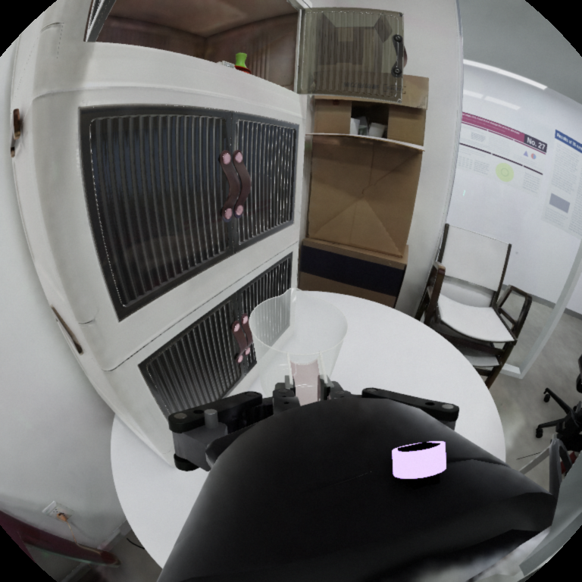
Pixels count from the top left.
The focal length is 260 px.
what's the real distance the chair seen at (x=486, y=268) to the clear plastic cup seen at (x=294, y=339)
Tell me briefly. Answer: Best guess: 151.2 cm.
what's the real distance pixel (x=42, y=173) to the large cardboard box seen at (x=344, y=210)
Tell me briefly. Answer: Best guess: 124.8 cm.
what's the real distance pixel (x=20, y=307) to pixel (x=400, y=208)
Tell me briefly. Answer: Best guess: 135.8 cm.
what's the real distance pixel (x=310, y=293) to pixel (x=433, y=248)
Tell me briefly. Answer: Best guess: 97.4 cm.
